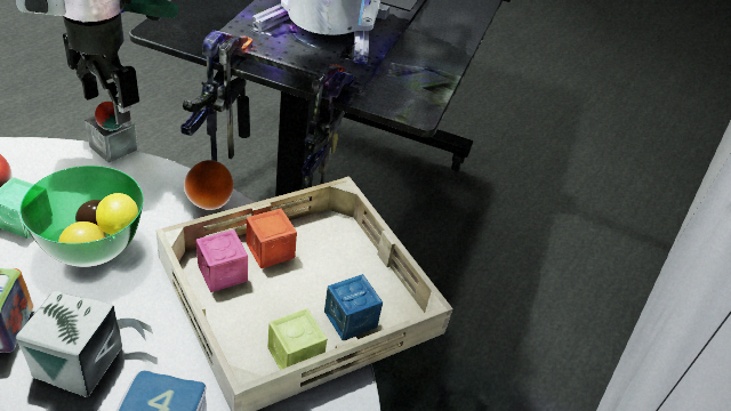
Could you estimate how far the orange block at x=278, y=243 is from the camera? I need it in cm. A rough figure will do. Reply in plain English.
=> Its depth is about 98cm.
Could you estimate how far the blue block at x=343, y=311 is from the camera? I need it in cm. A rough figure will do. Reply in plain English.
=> Its depth is about 89cm.
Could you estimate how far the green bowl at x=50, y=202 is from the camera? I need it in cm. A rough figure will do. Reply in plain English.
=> Its depth is about 97cm.
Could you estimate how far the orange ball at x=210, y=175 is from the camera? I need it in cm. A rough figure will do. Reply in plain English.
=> Its depth is about 103cm.
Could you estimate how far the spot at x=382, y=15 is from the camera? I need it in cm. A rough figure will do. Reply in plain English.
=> Its depth is about 144cm.
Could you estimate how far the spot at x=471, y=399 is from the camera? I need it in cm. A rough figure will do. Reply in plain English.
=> Its depth is about 175cm.
